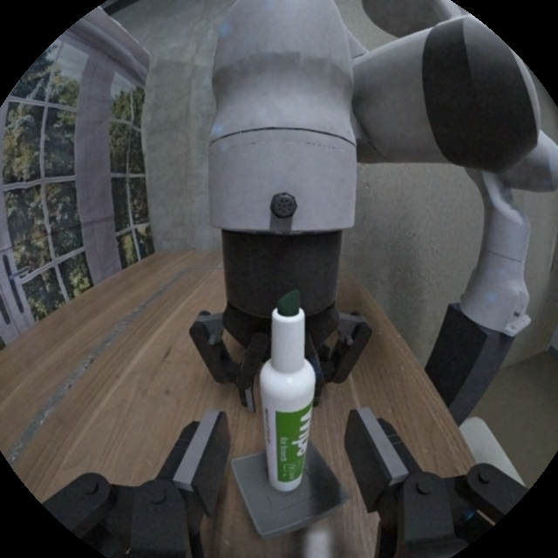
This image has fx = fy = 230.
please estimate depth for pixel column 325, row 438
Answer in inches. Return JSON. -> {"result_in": 6.6}
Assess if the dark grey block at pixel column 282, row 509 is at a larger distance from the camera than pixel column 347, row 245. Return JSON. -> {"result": false}
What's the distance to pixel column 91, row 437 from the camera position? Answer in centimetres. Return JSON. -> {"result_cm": 12.9}
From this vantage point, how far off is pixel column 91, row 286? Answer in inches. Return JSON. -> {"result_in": 19.5}
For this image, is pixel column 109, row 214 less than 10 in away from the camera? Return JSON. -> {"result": false}
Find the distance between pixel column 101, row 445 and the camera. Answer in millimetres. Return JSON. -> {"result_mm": 124}
